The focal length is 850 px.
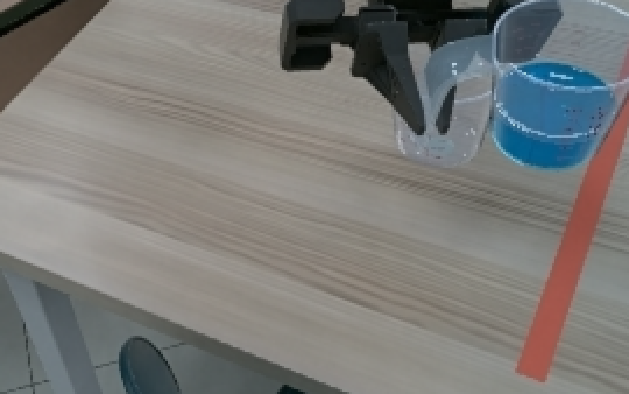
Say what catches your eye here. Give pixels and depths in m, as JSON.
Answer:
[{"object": "clear measuring cup", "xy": [548, 73], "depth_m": 0.634}]

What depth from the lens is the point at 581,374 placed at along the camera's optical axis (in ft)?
2.05

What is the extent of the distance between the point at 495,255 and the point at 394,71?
0.607 feet

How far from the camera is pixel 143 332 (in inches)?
59.98

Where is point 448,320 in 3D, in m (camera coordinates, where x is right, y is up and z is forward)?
(0.094, -0.090, 0.654)

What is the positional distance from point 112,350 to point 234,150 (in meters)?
0.83

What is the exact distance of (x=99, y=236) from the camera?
0.71 meters

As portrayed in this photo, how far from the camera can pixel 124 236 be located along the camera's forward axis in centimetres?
70.8

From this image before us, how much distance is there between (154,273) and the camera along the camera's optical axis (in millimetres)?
680

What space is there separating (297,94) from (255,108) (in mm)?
44

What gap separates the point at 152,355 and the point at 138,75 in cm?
34.3

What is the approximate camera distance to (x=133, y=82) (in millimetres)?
848

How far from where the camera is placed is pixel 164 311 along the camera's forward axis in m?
0.66

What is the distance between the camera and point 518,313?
0.66 meters

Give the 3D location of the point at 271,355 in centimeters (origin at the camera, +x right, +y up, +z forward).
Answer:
(-3.3, -11.6, 63.0)
